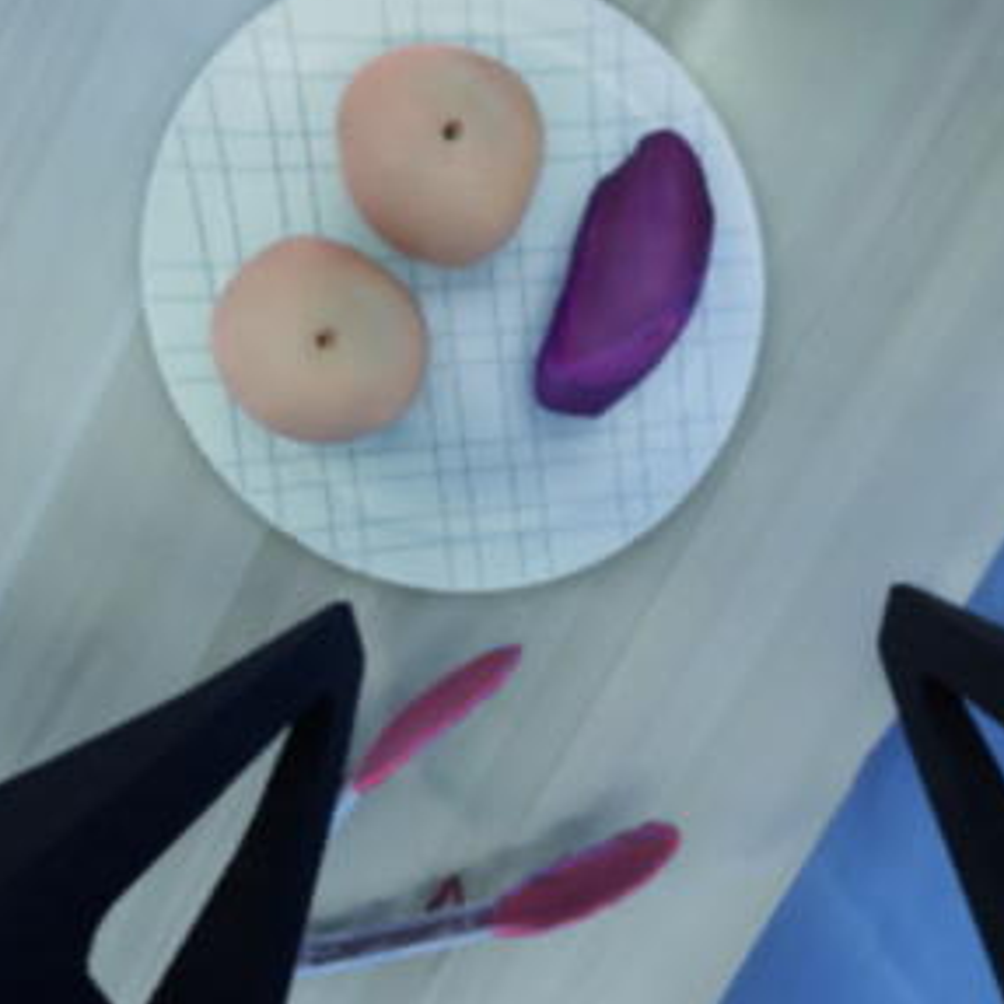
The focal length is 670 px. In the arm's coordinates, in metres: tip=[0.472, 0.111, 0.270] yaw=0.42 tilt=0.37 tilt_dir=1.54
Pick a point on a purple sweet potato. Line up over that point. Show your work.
Purple sweet potato: at (631, 302)
Going straight down, the gripper lands at: (529, 460)
Gap right in the picture: about 0.037 m
Gap up in the picture: about 0.063 m
Picture right, in the arm's axes = (cos(yaw), sin(yaw)) = (cos(0.42), sin(0.42)) = (0.913, 0.408)
Picture up, in the arm's axes = (-sin(yaw), cos(yaw)) = (-0.408, 0.913)
Move = gap right * picture right + gap up * picture up = 0.037 * (0.913, 0.408) + 0.063 * (-0.408, 0.913) = (0.008, 0.073) m
Goal = tip + move = (0.472, 0.111) + (0.008, 0.073) = (0.480, 0.184) m
Length of the move = sqrt(0.008^2 + 0.073^2) = 0.073 m
Lined up before the move (within 0.02 m)? 0.073 >= 0.02, so no
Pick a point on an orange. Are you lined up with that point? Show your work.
Orange: at (432, 117)
Going straight down, the gripper lands at: (529, 460)
Gap right in the picture: about -0.030 m
Gap up in the picture: about 0.123 m
Picture right, in the arm's axes = (cos(yaw), sin(yaw)) = (cos(0.42), sin(0.42)) = (0.913, 0.408)
Picture up, in the arm's axes = (-sin(yaw), cos(yaw)) = (-0.408, 0.913)
Move = gap right * picture right + gap up * picture up = -0.030 * (0.913, 0.408) + 0.123 * (-0.408, 0.913) = (-0.078, 0.100) m
Goal = tip + move = (0.472, 0.111) + (-0.078, 0.100) = (0.394, 0.211) m
Length of the move = sqrt((-0.078)^2 + 0.100^2) = 0.127 m
Lined up (within 0.02 m)? 0.127 >= 0.02, so no
